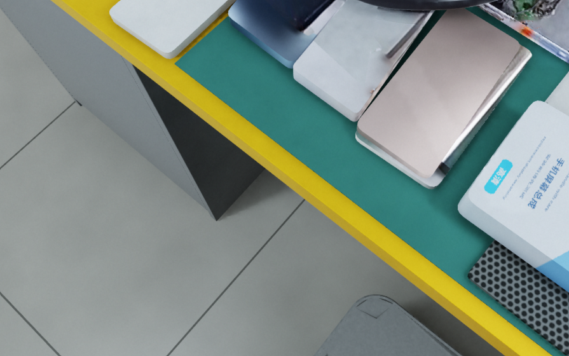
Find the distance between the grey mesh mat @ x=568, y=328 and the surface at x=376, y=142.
18.4 centimetres.
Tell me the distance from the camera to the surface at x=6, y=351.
108.8 centimetres.
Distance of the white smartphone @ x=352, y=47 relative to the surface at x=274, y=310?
77.3 centimetres.
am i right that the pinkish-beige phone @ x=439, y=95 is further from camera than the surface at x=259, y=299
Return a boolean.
False
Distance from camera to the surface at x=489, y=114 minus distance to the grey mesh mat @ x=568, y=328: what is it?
6.0 centimetres.
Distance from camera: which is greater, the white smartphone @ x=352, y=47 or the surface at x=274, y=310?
The surface at x=274, y=310.
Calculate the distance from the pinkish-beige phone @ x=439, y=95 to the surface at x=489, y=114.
4.3 centimetres.
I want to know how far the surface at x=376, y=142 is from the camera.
40.2 centimetres.
